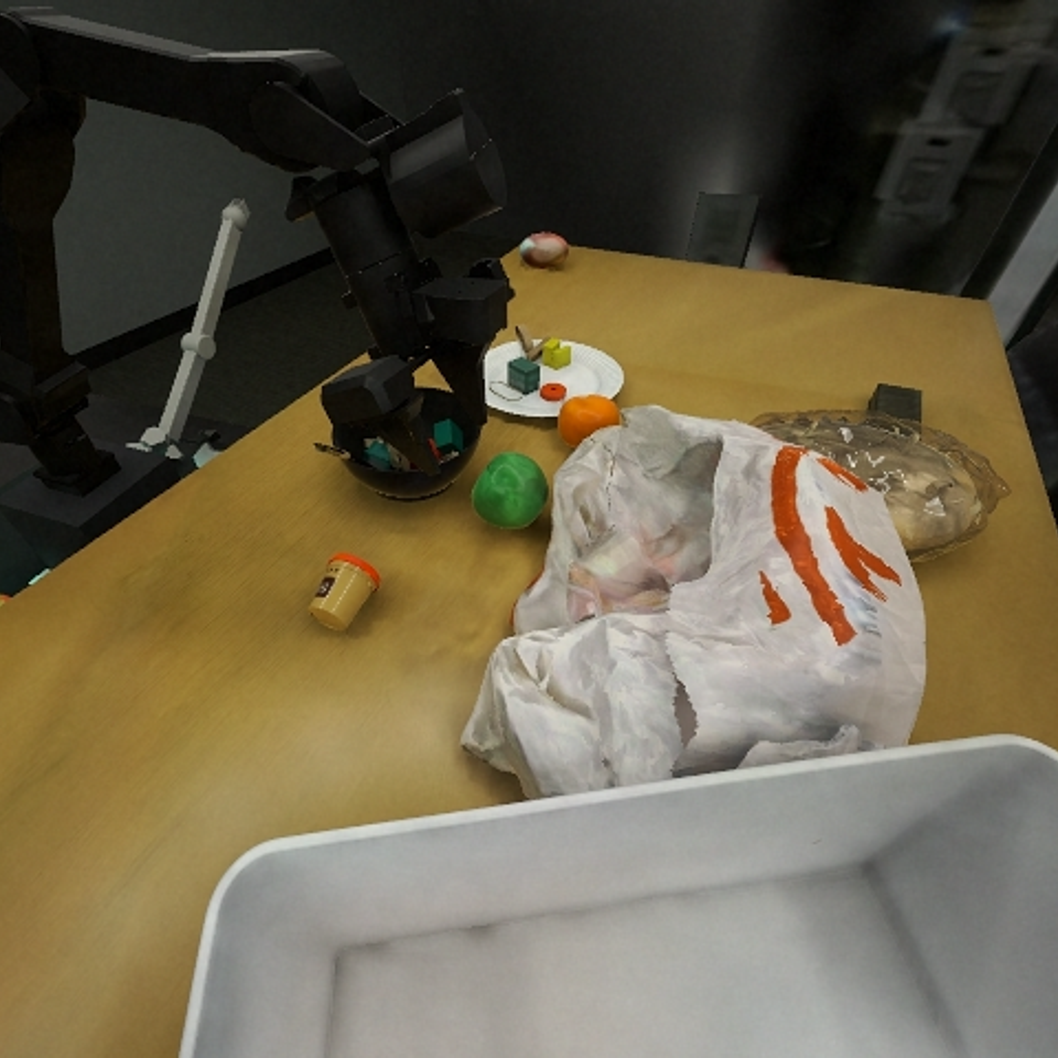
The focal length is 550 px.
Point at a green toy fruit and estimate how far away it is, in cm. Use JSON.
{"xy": [516, 481], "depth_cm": 54.1}
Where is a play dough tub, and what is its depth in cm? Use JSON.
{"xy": [333, 600], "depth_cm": 47.8}
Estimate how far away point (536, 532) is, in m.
0.587
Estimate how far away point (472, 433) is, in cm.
65.7
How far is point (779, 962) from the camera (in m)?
0.321
